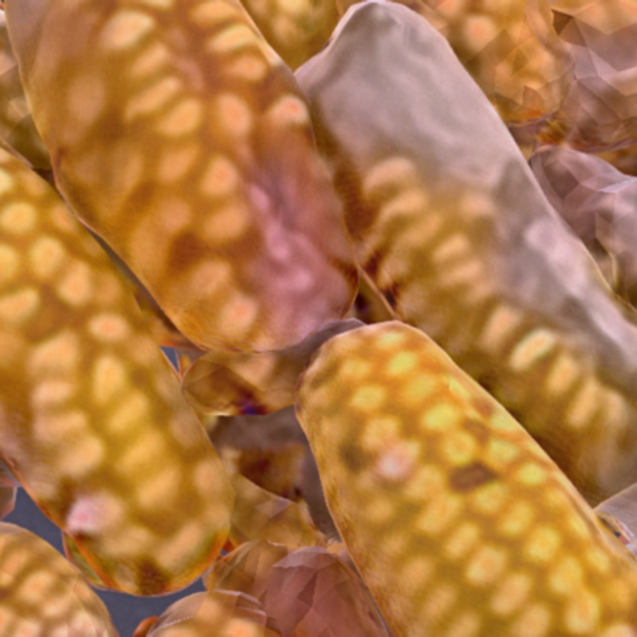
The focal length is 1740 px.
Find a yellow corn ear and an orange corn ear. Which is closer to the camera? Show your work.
Yellow corn ear: pixel (430, 433), depth ≈ 21.6 cm
Orange corn ear: pixel (234, 247), depth ≈ 24.2 cm
Depths: 21.6 < 24.2
Closer to the camera: yellow corn ear
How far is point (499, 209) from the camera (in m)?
0.247
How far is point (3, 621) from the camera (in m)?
0.246
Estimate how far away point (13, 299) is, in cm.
24.6
